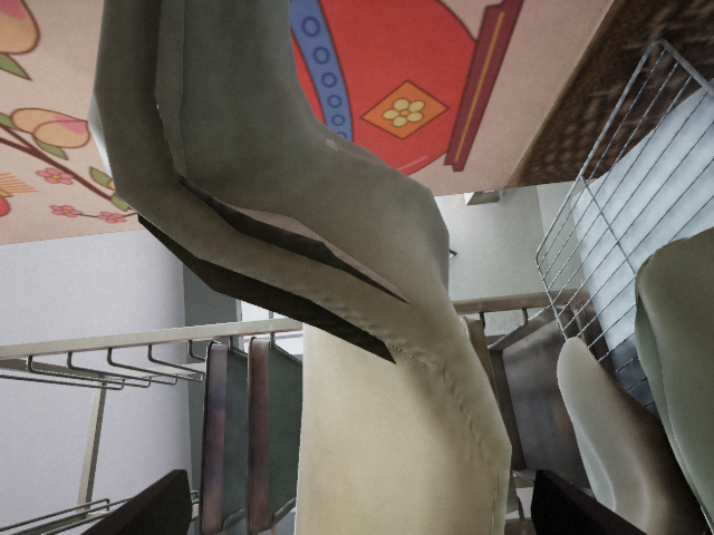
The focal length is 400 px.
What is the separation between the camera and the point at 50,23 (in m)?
0.330

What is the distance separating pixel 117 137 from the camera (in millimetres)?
46

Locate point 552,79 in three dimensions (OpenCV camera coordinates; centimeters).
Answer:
(21.5, -20.7, 44.0)

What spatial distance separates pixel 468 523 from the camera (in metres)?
0.050

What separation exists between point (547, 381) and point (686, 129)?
79.0 centimetres

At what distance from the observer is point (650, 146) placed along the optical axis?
1.401 feet

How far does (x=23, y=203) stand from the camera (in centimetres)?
58.9

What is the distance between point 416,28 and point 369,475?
0.393 m

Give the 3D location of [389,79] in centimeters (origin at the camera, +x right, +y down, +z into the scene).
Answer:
(3.5, -19.7, 42.0)

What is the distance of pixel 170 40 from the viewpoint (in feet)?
0.161

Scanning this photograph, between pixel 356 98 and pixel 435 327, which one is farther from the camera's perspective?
pixel 356 98

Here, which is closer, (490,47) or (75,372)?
(490,47)

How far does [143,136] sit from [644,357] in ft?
1.553

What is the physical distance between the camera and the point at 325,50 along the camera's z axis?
379 mm

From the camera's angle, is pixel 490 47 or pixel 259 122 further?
pixel 490 47

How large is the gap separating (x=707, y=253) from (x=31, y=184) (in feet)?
2.502

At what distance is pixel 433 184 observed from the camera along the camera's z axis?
64.5 cm

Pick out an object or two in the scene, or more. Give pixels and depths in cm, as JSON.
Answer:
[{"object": "oven mitt", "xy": [192, 116], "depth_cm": 5.2}, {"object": "metal tray trolley", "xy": [9, 351], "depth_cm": 92.8}, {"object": "white rectangular slab", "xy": [704, 116], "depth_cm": 36.2}, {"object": "wire rack", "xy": [681, 61], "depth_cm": 37.6}]
